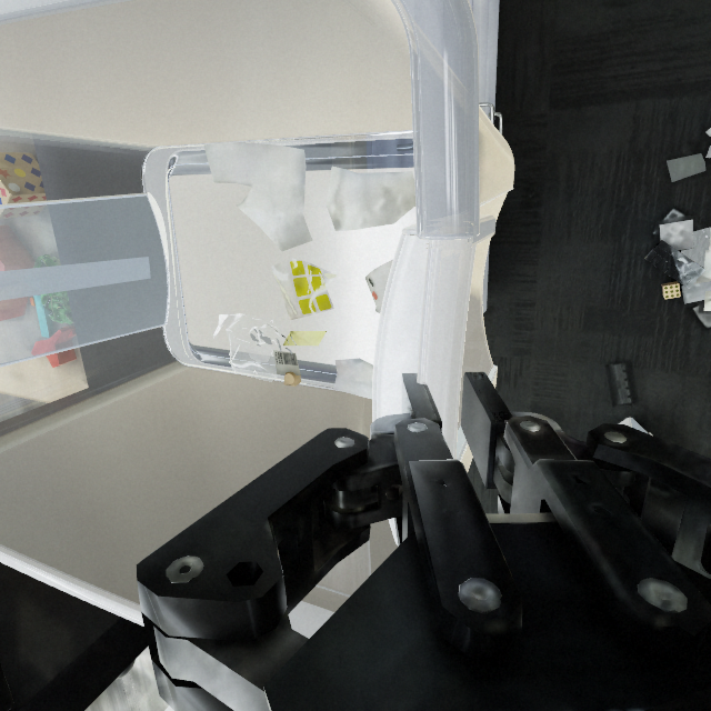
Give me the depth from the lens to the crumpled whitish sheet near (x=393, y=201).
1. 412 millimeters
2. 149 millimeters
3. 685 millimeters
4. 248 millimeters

1

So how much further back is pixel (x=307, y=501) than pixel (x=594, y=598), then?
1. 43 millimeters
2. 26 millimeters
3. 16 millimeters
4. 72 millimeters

2

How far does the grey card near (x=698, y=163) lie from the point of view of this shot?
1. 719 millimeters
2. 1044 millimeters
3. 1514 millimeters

2

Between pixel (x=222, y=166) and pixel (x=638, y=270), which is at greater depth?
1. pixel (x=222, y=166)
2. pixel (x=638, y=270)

2

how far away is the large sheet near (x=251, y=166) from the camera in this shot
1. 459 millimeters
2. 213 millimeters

1

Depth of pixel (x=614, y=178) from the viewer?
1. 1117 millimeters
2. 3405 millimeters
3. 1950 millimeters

1

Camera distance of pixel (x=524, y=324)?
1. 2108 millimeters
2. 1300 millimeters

2

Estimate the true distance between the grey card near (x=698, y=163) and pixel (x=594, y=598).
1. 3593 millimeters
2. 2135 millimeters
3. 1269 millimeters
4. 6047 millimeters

3

